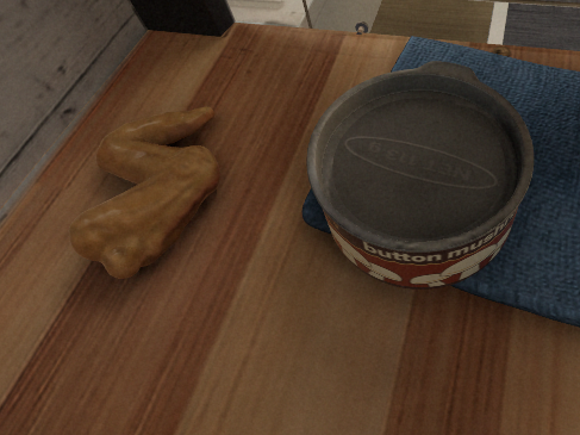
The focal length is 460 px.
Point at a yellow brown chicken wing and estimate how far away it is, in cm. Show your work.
Location: (186, 181)
Edges: (87, 259), (202, 107)
Size in the image = sqrt((202 - 87)^2 + (259 - 107)^2) = 191 px
True size ≈ 7.2 cm
Depth = focal length * true size / size in the image = 460 * 7.2 / 191 = 17.3 cm
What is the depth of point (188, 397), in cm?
14.0
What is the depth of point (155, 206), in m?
0.158
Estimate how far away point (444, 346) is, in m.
0.139
